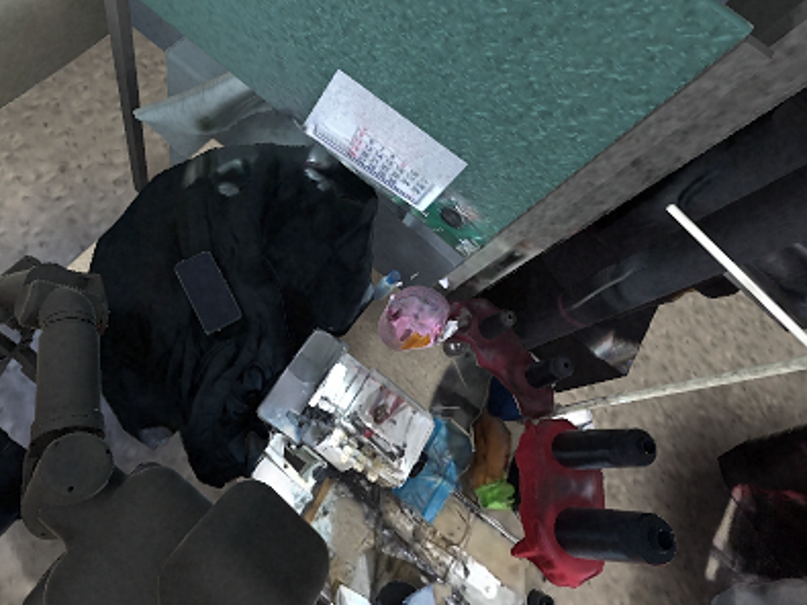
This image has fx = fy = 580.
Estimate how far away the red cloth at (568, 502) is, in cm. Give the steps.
True size ≈ 15.6 cm
Opposite edges: (520, 502), (604, 502)
Size in the image = 604 - 520 = 84 px
Distance from the camera = focal length * true size / size in the image = 580 * 15.6 / 84 = 107.7 cm
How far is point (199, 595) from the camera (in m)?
0.560
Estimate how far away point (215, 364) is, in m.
1.119
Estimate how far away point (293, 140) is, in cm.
151.0
